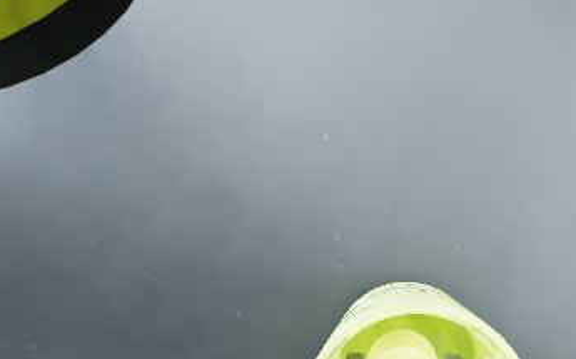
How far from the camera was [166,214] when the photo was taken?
0.913 ft

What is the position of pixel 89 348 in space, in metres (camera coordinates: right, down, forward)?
(-0.111, 0.099, 0.277)

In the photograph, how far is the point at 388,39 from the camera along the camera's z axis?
0.264m

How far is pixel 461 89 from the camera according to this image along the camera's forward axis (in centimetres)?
25.0

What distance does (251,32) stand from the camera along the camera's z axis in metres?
0.283

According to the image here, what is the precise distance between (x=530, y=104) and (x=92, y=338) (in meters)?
0.287

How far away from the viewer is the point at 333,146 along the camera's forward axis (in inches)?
10.31

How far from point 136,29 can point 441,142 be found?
0.193 meters

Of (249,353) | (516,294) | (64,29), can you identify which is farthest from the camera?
(249,353)

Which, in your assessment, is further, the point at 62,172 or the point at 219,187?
the point at 62,172

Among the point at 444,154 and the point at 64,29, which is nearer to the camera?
the point at 64,29

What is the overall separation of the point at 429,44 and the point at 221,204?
0.154 metres

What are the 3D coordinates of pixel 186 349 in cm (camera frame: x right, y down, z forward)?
(-5.6, 9.9, 26.4)

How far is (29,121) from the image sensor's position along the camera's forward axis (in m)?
0.305

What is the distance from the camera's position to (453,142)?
0.808 feet

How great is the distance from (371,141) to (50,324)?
8.41 inches

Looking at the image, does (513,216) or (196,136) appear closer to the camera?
(513,216)

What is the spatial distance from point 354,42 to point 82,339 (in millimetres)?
234

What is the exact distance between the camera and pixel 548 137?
234 millimetres

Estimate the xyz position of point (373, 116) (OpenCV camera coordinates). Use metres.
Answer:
(0.051, -0.037, 0.259)

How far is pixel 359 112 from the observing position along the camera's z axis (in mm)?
261

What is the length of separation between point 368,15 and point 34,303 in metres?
0.256

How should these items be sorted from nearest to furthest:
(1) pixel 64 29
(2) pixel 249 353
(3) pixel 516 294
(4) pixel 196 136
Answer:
1. (1) pixel 64 29
2. (3) pixel 516 294
3. (2) pixel 249 353
4. (4) pixel 196 136
